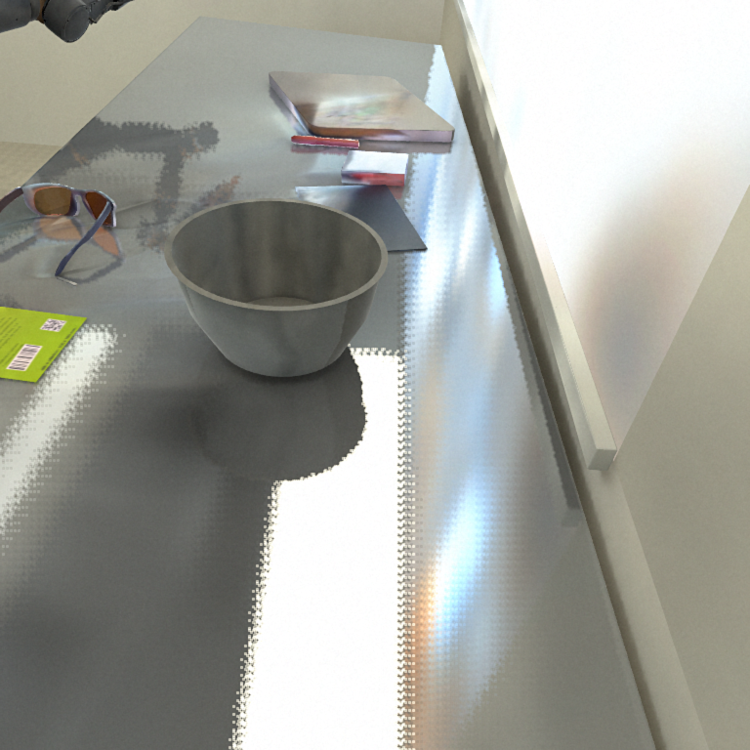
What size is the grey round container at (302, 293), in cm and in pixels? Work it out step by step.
Real size ≈ 21.8 cm
Opposite edges: (165, 242), (367, 317)
Size in the image = √((367 − 165)² + (317 − 242)²) = 215 px
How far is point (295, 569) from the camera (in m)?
0.50
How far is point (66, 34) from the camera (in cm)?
123.2
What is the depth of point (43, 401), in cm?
60.6
